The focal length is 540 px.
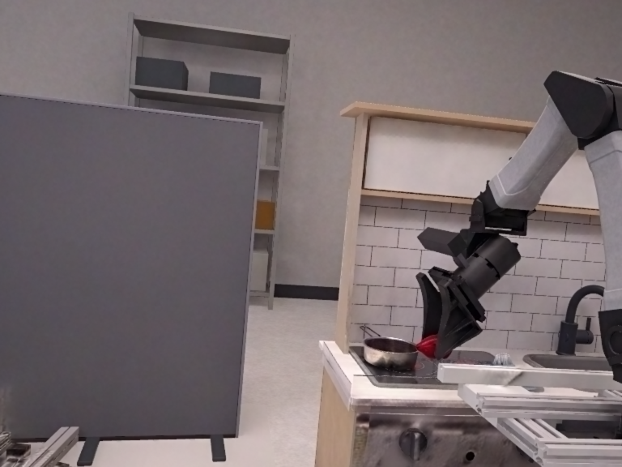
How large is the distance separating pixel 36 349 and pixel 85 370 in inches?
5.93

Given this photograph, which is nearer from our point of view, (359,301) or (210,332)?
(359,301)

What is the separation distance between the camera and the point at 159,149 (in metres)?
1.59

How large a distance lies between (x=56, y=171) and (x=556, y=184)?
130.4 cm

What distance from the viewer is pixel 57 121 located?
1.52 meters

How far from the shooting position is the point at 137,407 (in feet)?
5.42

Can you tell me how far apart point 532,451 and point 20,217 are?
146.7 centimetres

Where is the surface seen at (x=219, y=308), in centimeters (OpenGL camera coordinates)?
(-28.5, -23.4, -167.9)

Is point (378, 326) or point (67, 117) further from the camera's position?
point (67, 117)

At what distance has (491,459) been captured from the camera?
2.621 ft

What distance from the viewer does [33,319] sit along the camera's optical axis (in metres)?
1.56

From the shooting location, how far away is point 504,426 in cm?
58.5

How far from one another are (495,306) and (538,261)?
0.13 meters

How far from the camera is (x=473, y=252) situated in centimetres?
88.9

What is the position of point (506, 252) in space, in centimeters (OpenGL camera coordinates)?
(30.2, -2.9, -82.8)

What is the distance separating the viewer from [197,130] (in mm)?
1611
